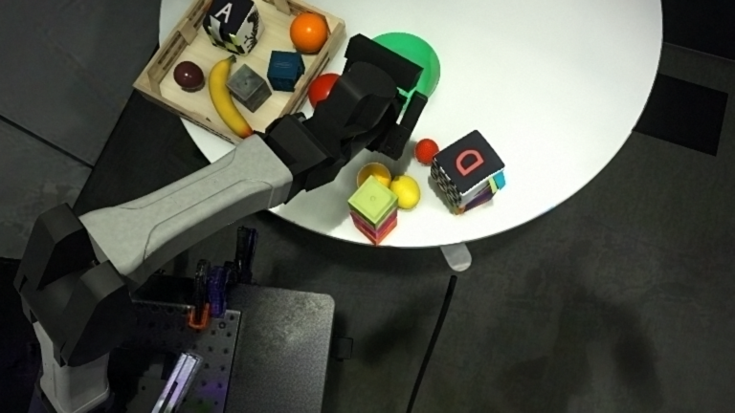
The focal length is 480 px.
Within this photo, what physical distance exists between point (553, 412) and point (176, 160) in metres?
1.480

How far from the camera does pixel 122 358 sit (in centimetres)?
73.8

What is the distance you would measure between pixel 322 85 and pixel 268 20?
233 mm

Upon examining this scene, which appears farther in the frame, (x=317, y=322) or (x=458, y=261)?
(x=458, y=261)

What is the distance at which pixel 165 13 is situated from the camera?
0.987 m

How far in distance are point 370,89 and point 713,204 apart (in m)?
1.557

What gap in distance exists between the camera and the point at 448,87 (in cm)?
91.8

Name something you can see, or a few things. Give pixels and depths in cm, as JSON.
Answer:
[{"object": "green cube", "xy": [367, 199], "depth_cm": 70.7}, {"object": "yellow toy banana", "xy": [216, 82], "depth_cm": 89.7}, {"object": "blue block", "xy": [278, 73], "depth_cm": 87.8}, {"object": "pink block", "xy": [386, 226], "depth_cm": 79.6}, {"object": "gray block", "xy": [258, 94], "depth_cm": 89.0}]

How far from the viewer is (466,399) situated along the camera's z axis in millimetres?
1463

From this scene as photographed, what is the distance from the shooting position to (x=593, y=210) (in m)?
1.588

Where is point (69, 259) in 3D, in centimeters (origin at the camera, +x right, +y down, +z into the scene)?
(-25.1, 4.5, 40.6)

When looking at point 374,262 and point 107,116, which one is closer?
point 374,262

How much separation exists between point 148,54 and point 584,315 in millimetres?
1761

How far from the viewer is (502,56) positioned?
929 mm

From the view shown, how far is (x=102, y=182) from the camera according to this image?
66.82 inches

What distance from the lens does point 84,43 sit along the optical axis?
1.485 metres

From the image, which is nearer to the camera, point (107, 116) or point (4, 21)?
point (4, 21)

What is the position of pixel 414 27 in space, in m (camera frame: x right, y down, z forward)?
(0.094, -0.354, 0.953)
